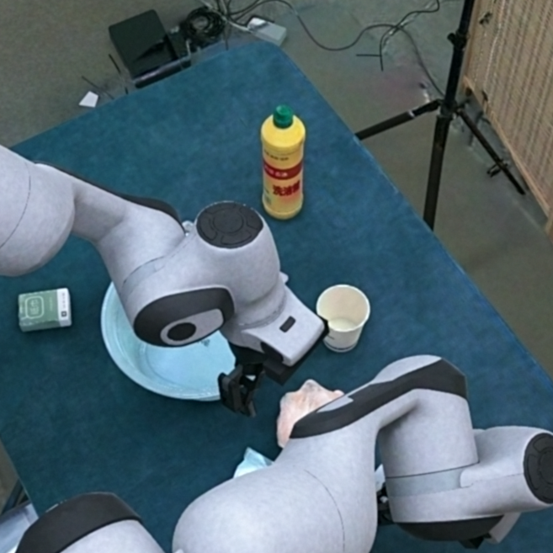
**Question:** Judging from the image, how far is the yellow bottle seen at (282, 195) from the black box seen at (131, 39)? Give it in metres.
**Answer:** ~1.37m

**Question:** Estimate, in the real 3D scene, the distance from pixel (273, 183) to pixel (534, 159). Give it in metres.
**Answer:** ~1.10m

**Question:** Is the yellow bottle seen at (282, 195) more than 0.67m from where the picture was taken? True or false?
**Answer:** true

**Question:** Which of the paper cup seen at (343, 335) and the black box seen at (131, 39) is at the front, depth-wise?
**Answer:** the paper cup

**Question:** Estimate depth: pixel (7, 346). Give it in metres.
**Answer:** ~1.62m

